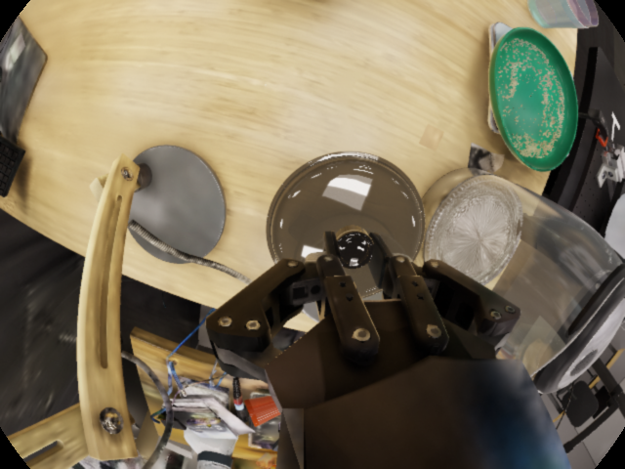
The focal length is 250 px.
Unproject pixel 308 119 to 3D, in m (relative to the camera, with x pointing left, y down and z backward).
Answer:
(0.004, -0.118, -0.241)

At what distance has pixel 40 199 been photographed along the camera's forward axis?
0.247 metres

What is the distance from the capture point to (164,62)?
20.2cm

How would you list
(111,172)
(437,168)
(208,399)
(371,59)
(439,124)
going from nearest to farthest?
1. (111,172)
2. (371,59)
3. (439,124)
4. (437,168)
5. (208,399)

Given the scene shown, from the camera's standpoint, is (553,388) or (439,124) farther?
(439,124)

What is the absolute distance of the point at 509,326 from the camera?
0.263ft

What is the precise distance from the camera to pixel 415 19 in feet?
0.633

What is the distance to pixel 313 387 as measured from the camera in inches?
2.41

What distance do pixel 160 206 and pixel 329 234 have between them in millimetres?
214

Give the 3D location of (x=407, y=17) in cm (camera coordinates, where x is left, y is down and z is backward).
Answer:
(-10.5, -24.0, -19.2)

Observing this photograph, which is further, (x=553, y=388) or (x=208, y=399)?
(x=208, y=399)

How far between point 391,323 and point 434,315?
16 millimetres

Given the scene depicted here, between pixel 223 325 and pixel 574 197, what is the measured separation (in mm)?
562

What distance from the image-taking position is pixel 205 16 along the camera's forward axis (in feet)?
0.604

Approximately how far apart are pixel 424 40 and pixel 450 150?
13.4cm

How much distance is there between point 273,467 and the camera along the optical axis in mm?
775

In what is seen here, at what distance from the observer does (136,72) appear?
20.1 centimetres
